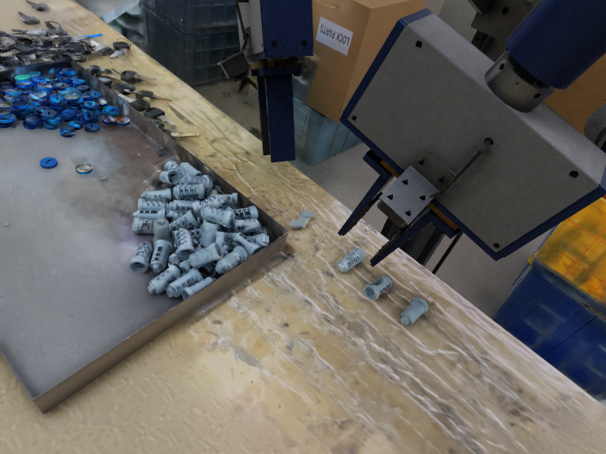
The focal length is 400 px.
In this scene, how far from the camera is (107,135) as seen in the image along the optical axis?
530 millimetres

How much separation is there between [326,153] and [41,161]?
5.909 ft

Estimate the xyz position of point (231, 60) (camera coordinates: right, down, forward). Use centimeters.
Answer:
(-7.1, -16.5, 39.8)

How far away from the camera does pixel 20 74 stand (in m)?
0.566

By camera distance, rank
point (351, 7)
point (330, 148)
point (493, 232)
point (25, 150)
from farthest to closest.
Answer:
1. point (330, 148)
2. point (351, 7)
3. point (25, 150)
4. point (493, 232)

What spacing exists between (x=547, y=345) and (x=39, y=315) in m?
1.686

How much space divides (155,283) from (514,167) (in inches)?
11.99

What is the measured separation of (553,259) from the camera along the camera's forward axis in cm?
136.4

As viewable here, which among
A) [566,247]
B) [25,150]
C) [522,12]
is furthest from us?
[566,247]

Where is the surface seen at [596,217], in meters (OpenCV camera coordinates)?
(0.881, -0.030, 1.208)

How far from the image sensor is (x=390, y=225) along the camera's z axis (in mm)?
1056

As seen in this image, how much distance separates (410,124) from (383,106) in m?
0.022

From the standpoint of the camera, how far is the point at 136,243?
41.6 cm

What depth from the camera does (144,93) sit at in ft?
2.025

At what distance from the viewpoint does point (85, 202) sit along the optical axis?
1.447 feet

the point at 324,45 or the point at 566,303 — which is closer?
the point at 566,303

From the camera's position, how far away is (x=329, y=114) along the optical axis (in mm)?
1901

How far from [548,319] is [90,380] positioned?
62.06 inches

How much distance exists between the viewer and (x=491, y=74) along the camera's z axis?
23.5 cm

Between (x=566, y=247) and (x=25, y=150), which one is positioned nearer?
(x=25, y=150)

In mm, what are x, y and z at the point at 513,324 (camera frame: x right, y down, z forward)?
(825, 382, 1580)

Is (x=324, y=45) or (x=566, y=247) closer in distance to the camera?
(x=566, y=247)

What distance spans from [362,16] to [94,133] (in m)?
1.366
